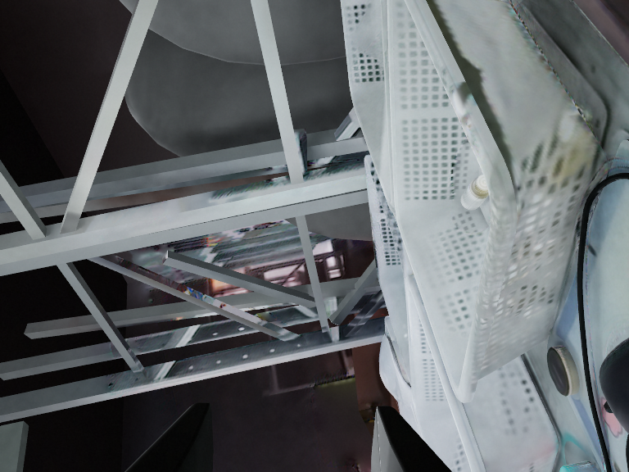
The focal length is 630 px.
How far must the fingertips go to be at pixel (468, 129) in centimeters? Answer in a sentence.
I'd put it at 38.3 centimetres.
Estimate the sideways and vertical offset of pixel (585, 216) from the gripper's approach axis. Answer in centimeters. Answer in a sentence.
Aligning the claw with pixel (585, 216) in the tool frame takes 22.3 centimetres to the right and 12.0 centimetres down.
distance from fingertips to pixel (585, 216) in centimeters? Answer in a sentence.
It measures 44.7 centimetres.
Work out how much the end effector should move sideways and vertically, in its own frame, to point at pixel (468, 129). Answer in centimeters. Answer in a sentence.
Shift 12.1 centimetres to the right and 4.6 centimetres down.
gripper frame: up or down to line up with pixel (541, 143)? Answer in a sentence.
For pointing at pixel (541, 143), the required vertical shift in the gripper's own frame is down.
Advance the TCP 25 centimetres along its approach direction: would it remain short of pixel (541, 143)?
Yes
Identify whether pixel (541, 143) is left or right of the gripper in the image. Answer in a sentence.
For pixel (541, 143), it's right.
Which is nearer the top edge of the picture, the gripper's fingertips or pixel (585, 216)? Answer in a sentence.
Pixel (585, 216) is nearer the top of the picture than the gripper's fingertips.
